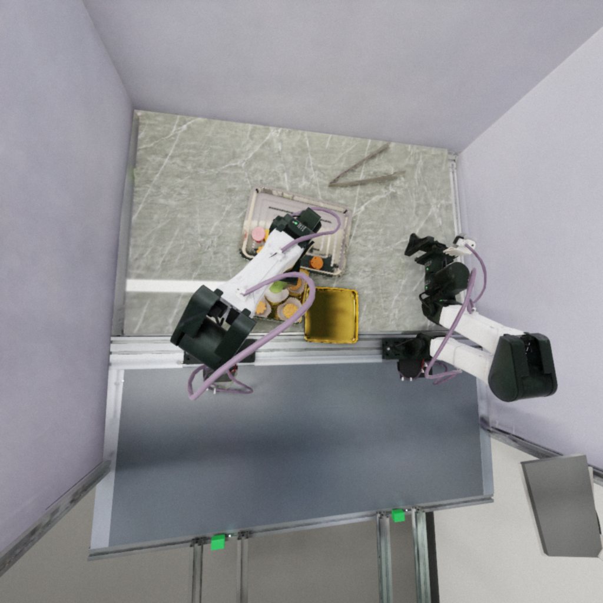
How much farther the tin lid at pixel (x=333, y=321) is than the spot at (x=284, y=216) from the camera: 36.9 cm.
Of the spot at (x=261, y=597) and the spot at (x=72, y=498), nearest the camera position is the spot at (x=72, y=498).
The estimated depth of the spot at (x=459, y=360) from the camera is 64.4 cm.
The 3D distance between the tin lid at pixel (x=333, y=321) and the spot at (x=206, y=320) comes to 51.6 cm.
